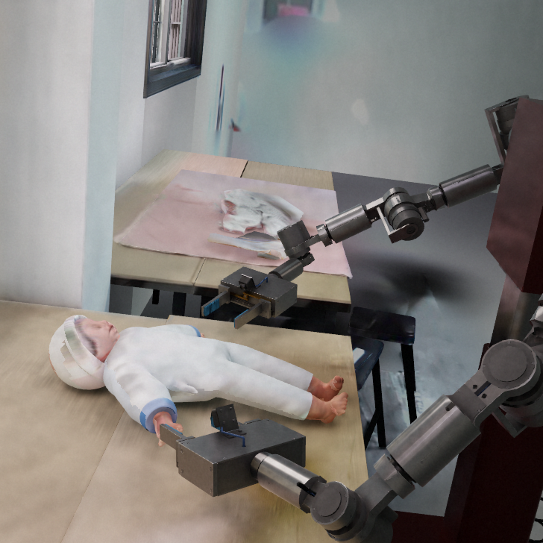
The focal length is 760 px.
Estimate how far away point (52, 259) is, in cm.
159.9
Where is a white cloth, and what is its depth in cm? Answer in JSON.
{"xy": [253, 239], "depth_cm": 229.4}
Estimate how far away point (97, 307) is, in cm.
177.8
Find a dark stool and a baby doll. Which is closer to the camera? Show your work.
Dark stool: at (370, 343), depth ≈ 250.9 cm
Baby doll: at (146, 368), depth ≈ 122.9 cm
Compare the depths: 122.9 < 250.9
Closer: baby doll
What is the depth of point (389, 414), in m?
2.961
